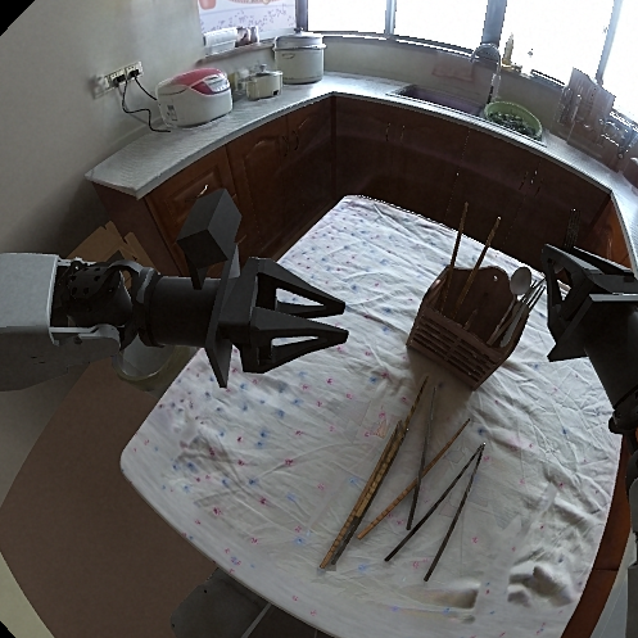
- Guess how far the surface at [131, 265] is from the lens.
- 21.0 centimeters
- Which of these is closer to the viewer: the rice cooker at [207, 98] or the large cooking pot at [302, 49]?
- the rice cooker
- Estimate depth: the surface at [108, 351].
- 21.4 centimeters
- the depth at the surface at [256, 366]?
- 23.8 centimeters
